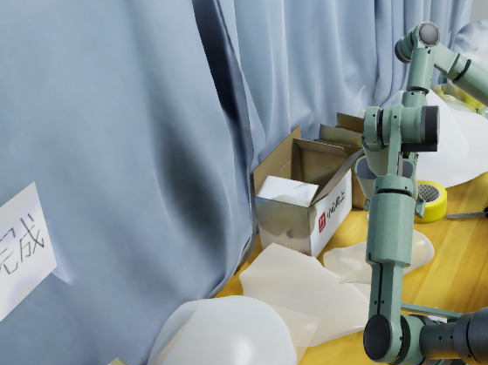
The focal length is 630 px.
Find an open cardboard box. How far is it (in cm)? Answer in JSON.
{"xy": [300, 205], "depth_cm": 128.8}
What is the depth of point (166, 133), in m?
0.979
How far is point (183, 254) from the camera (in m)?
1.129
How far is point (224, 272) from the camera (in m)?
1.245
